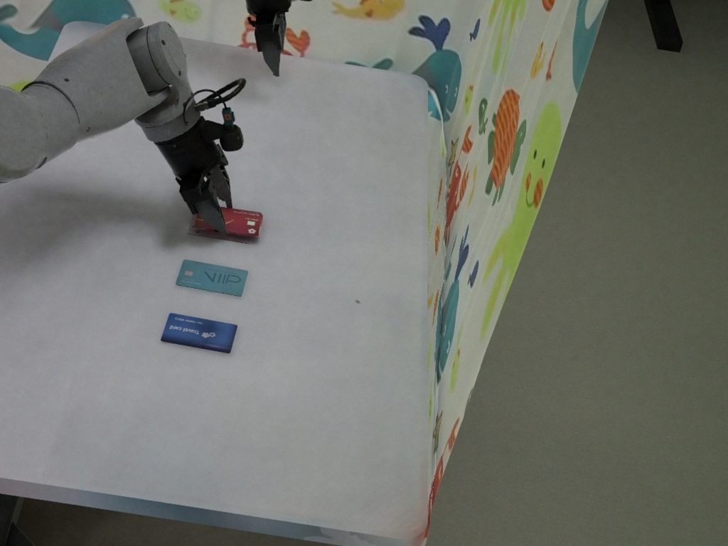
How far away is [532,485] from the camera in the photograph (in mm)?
2578

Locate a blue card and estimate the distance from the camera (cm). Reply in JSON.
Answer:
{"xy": [180, 330], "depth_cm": 165.2}

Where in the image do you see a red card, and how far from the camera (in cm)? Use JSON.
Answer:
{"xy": [238, 225], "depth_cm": 181.5}

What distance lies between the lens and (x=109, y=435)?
4.927ft

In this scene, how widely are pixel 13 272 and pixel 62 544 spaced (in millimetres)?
766

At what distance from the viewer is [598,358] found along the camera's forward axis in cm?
290.5

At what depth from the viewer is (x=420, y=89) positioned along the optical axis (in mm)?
2202

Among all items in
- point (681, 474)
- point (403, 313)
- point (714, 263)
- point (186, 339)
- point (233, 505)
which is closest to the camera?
point (233, 505)

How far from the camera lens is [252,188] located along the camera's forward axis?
1.913 metres

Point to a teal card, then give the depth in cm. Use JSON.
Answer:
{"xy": [219, 282], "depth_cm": 173.5}

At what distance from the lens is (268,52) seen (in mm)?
2025

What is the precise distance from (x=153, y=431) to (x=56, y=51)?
0.838 m

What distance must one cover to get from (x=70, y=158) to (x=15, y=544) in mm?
637

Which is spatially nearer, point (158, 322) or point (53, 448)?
point (53, 448)

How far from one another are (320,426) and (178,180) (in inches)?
15.99

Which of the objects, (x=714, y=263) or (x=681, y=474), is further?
(x=714, y=263)

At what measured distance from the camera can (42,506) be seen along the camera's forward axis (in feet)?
7.737

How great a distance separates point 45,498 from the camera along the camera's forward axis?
144.6 centimetres

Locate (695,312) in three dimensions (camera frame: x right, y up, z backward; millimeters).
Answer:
(754, -90, -3087)

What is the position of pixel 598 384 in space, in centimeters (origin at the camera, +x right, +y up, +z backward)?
(49.0, -23.3, -283.9)
